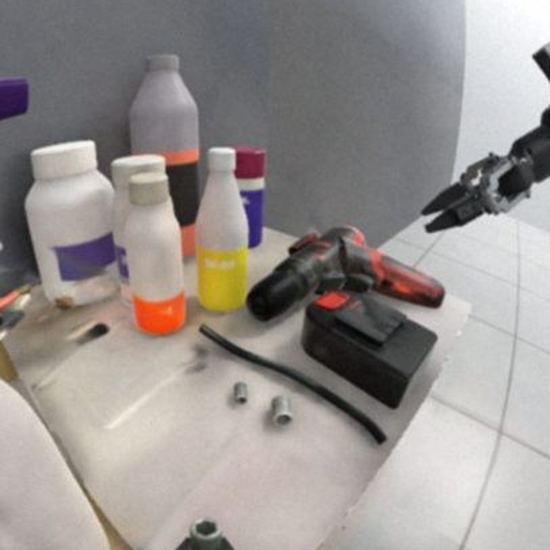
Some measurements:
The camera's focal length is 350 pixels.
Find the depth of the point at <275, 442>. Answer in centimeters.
Around 21.5 cm.

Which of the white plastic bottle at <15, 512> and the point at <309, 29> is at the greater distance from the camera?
The point at <309, 29>.

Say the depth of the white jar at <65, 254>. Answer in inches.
Around 11.8 in.

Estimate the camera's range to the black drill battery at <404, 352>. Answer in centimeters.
Around 25.4 cm.

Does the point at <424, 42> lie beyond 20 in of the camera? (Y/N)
Y.

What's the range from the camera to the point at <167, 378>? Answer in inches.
Around 10.1 in.

